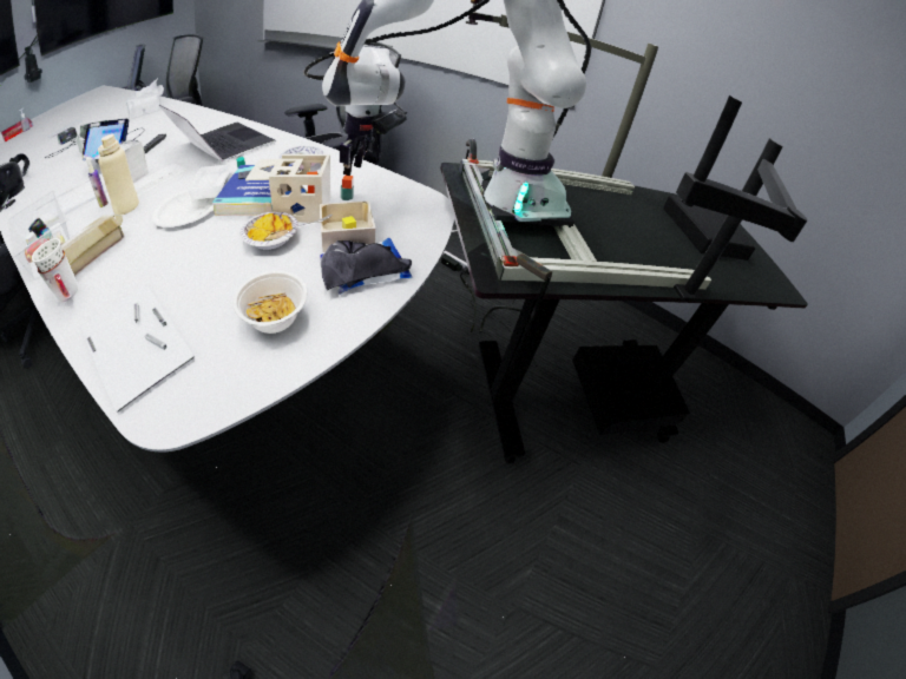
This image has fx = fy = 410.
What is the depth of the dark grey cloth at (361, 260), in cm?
90.0
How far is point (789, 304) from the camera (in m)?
1.02
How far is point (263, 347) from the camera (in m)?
0.75
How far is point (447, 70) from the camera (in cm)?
194.8
